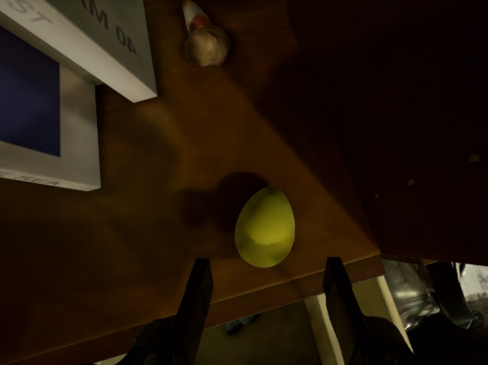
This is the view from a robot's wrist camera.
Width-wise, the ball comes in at three centimetres.
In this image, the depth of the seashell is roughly sixteen centimetres.
